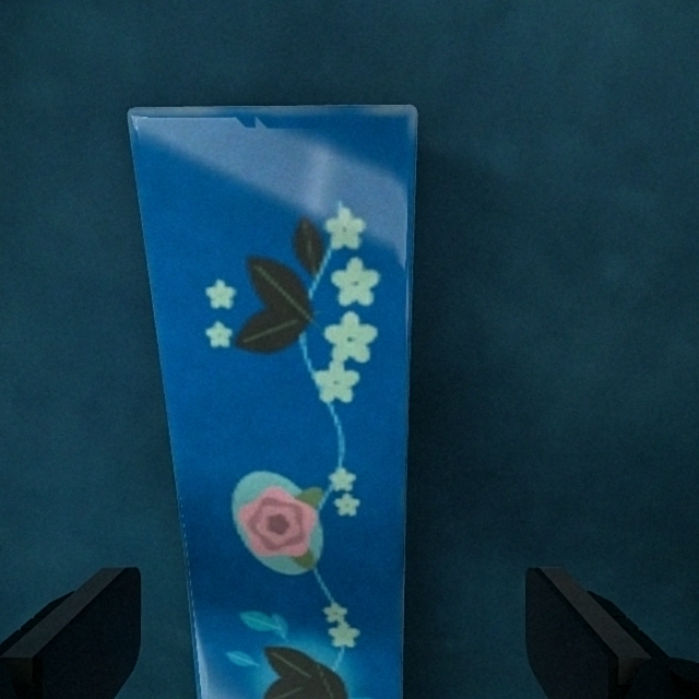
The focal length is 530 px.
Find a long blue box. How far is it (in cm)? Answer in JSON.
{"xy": [271, 327], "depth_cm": 10.3}
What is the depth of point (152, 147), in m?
0.09
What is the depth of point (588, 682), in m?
0.09
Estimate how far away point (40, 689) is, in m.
0.08
